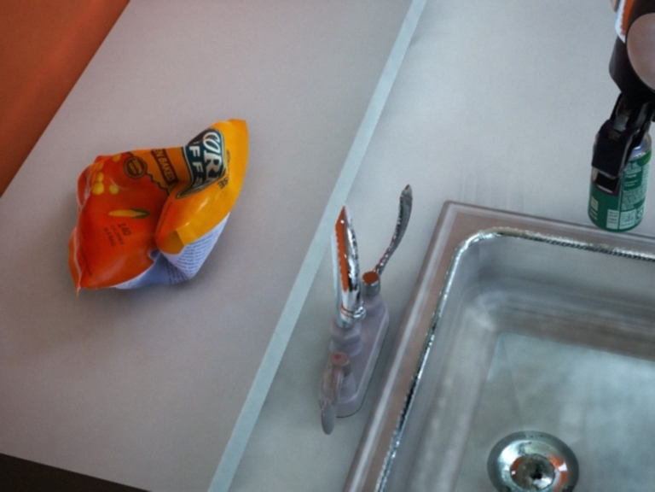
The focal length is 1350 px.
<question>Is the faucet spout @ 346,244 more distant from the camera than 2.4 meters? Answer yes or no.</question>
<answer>No</answer>
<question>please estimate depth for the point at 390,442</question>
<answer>Estimated at 1.25 meters.</answer>
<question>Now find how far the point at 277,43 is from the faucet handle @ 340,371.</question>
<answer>About 0.45 meters apart.</answer>
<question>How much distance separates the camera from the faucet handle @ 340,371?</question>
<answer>1.23 meters.</answer>
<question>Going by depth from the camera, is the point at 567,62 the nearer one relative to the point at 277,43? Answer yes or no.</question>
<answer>No</answer>
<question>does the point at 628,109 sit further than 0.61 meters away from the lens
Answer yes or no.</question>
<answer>Yes</answer>
